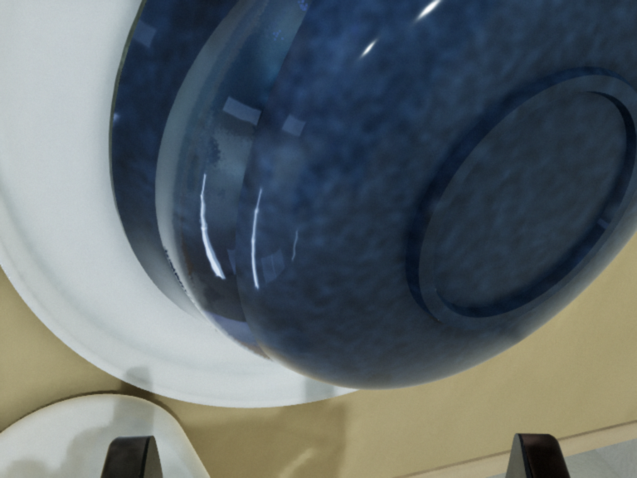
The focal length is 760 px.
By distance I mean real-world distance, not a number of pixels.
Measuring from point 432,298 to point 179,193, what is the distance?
2.70 inches

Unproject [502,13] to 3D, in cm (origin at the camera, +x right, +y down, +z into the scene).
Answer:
(3.8, -4.7, 15.8)

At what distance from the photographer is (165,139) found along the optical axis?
0.607 ft

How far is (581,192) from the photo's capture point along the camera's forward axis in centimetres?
20.4

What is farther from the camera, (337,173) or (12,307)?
(12,307)

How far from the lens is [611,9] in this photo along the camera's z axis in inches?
6.70

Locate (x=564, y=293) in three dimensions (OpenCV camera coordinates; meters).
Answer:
(0.076, 0.017, 0.235)

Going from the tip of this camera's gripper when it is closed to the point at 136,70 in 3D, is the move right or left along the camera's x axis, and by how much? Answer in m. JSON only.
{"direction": "left", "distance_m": 0.047}

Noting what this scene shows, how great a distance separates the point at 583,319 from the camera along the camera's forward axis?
409 millimetres

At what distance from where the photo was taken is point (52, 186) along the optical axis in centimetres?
20.2

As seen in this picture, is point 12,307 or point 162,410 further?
point 162,410

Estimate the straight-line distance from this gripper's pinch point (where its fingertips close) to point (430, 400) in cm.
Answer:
25.3

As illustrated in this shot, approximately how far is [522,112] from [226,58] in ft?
0.22

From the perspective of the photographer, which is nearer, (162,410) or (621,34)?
(621,34)

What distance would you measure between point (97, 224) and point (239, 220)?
58mm

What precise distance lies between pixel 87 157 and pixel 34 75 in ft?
0.09

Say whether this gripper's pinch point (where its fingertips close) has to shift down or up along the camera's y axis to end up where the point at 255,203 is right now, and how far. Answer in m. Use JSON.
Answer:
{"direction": "up", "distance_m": 0.045}

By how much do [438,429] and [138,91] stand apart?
0.916ft

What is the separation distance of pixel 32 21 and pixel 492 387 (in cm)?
30.7

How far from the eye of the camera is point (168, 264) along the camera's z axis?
8.30 inches

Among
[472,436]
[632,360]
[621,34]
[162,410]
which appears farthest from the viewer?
[632,360]

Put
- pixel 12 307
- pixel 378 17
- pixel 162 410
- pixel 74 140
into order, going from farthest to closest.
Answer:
pixel 162 410, pixel 12 307, pixel 74 140, pixel 378 17

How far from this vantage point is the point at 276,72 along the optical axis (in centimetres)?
16.4

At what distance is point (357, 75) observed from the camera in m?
0.16

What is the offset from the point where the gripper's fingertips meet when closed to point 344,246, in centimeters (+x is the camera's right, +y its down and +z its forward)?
(0.3, -3.5, 3.7)

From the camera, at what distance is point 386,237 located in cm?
17.9

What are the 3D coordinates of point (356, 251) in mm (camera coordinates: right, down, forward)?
(9, 3, 178)
